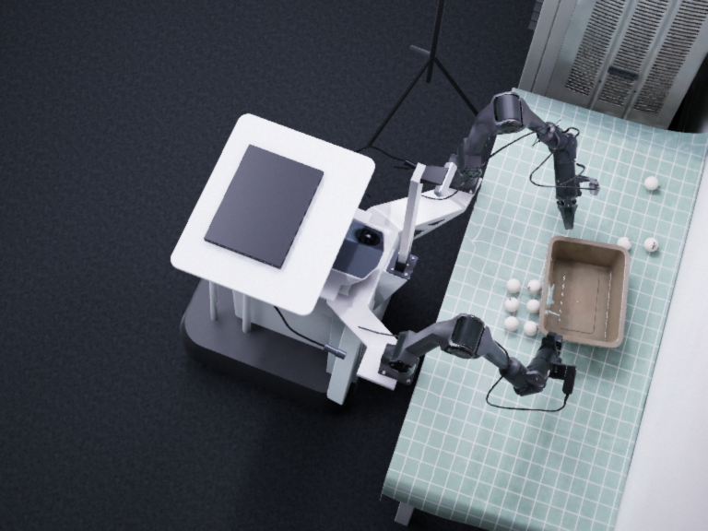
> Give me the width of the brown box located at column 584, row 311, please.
about 24 cm
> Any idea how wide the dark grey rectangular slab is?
about 23 cm
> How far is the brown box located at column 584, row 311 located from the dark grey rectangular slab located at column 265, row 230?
about 92 cm
